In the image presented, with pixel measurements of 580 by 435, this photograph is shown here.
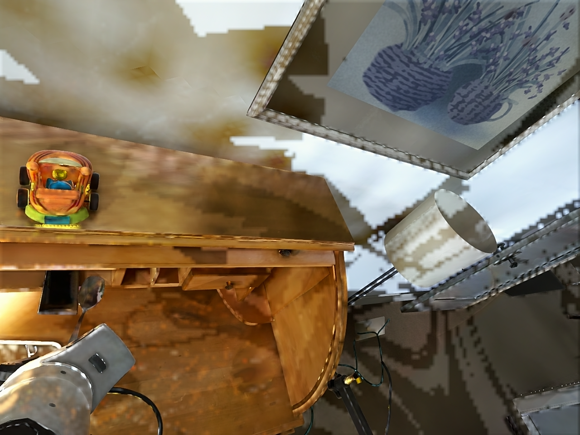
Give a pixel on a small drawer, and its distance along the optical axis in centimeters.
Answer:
(219, 278), 78.4 centimeters

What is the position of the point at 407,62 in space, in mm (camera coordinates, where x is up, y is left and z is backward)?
(333, -253, -683)

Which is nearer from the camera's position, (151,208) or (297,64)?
(151,208)

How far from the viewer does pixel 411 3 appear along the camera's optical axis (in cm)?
57.6

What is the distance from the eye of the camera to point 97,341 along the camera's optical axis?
363mm

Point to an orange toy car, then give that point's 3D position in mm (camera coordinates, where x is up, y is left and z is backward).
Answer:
[61,172], at (66, 332, -462)

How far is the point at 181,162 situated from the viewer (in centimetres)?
66.6

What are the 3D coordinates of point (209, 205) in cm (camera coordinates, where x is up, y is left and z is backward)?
(2.5, 16.2, -63.5)

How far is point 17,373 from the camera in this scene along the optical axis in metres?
0.317

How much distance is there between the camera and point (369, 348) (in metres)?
2.117

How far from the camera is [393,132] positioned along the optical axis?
2.831 ft

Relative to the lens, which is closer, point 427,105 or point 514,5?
point 514,5

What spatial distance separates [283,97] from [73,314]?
0.616m

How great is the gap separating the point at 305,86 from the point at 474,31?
36.8cm

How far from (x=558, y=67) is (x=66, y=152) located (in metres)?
1.120

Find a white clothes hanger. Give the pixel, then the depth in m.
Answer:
[16,341], 0.685 m

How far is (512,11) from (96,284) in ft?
3.250

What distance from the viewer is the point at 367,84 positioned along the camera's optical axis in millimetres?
705

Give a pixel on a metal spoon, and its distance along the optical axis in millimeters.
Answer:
[87,295], 601 millimeters

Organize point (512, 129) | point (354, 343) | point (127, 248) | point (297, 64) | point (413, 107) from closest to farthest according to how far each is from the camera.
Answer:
point (127, 248)
point (297, 64)
point (413, 107)
point (512, 129)
point (354, 343)

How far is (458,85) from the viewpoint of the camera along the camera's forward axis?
77.7 cm
